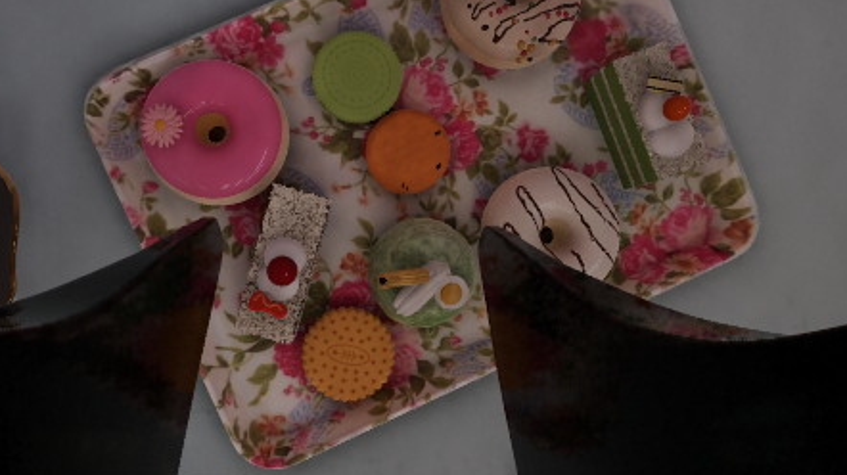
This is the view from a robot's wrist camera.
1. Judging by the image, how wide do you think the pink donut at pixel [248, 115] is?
0.070 meters
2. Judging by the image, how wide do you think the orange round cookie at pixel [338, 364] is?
0.048 meters
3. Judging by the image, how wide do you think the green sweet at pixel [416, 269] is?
0.055 meters
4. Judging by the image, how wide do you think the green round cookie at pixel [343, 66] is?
0.046 meters
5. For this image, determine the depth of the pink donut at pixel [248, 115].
0.244 meters
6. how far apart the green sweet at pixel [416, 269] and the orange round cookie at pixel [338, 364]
0.071 meters
